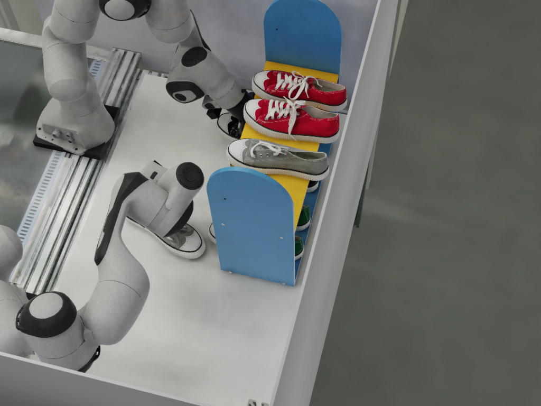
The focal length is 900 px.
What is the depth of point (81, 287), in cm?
238.8
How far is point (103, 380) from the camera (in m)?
1.319
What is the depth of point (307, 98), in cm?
228.8
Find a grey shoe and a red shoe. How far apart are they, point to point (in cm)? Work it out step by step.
Grey shoe: at (244, 153), depth ≈ 219.8 cm
Red shoe: at (265, 121), depth ≈ 225.2 cm
Gap in the image plane ≈ 9.6 cm
Depth gap = 225.2 − 219.8 = 5.4 cm
Straight-line distance = √(gap in the image plane² + depth gap²) = √(9.6² + 5.4²) = 11.0 cm
